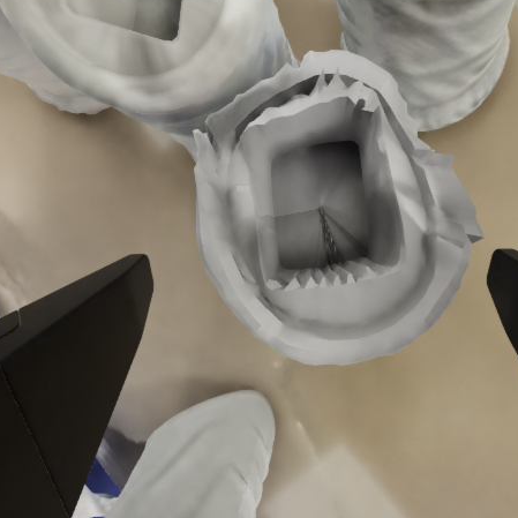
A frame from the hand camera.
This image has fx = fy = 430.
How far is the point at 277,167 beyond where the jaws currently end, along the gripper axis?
Still 0.012 m.
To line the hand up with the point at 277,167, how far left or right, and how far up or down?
Adjust 0.011 m to the left and 0.023 m up.
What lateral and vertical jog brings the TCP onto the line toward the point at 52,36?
0.058 m to the left and 0.053 m up, roughly.
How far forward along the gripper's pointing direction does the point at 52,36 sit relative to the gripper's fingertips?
Approx. 0.007 m.
